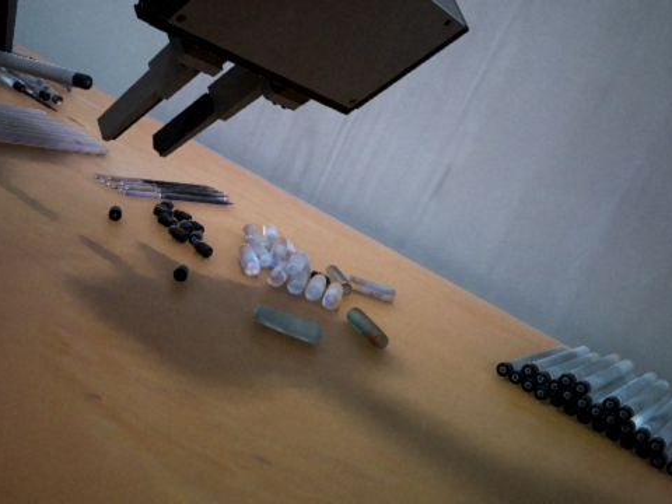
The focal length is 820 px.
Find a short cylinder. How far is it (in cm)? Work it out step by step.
Location: (280, 318)
Edge pixels: (255, 311), (321, 336)
Apparent size = √((321 − 255)² + (336 − 311)²) = 71 px
Real size ≈ 3.8 cm
Distance from the camera = focal length × real size ÷ apparent size = 820 × 3.8 ÷ 71 = 43.9 cm
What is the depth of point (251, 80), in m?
0.43
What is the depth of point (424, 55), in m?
0.43
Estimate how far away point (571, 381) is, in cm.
50.4
